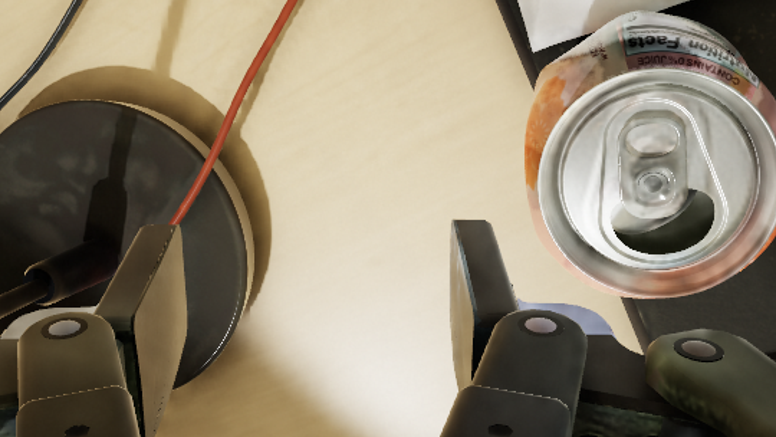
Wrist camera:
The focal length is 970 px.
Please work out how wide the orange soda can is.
63 mm

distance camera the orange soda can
221 mm

